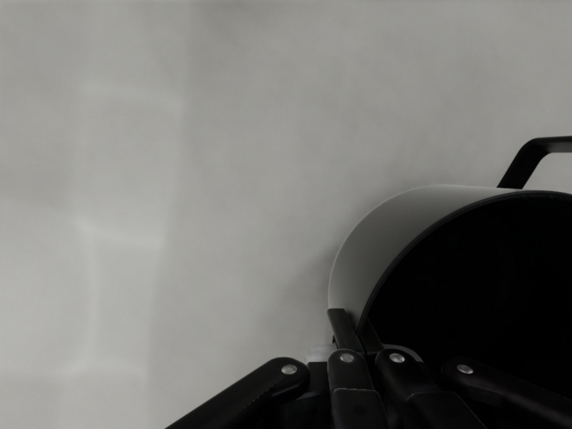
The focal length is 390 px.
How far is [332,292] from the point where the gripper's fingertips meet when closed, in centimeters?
3.0

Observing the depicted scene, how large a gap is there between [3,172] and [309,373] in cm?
21.7

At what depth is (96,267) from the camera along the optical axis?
0.781ft

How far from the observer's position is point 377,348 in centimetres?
12.9

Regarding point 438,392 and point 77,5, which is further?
point 77,5

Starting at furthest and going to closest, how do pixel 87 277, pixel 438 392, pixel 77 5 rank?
pixel 87 277, pixel 77 5, pixel 438 392

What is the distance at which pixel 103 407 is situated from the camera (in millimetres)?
255

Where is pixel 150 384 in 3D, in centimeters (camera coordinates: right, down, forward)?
(-8.9, 11.1, 25.4)

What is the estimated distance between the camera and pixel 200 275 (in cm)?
24.4

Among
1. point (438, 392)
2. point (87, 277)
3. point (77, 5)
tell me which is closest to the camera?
point (438, 392)

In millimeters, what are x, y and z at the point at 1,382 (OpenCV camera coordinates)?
(-181, 107, 247)

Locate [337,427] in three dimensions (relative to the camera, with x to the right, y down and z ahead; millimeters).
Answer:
(11, 46, 84)

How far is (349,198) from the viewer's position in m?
0.242

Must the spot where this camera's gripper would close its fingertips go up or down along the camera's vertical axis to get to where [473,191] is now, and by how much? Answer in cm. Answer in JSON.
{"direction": "up", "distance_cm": 5.9}

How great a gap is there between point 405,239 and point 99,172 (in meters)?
0.181

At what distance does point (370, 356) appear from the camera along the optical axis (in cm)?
12.7

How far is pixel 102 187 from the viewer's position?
230 millimetres

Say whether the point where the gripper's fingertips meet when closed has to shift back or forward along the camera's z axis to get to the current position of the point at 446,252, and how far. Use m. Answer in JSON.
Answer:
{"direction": "forward", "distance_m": 0.061}

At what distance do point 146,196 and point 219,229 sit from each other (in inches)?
1.89

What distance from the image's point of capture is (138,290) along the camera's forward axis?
0.242 meters

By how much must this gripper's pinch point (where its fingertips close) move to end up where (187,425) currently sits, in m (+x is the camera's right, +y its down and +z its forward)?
(-0.048, -0.001, -0.077)

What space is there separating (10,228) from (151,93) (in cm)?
11.7

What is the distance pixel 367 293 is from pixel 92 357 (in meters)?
0.198

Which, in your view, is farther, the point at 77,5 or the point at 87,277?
the point at 87,277

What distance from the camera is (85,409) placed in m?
0.254

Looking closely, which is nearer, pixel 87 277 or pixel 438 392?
pixel 438 392

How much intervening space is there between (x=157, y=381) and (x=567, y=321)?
24.1 centimetres
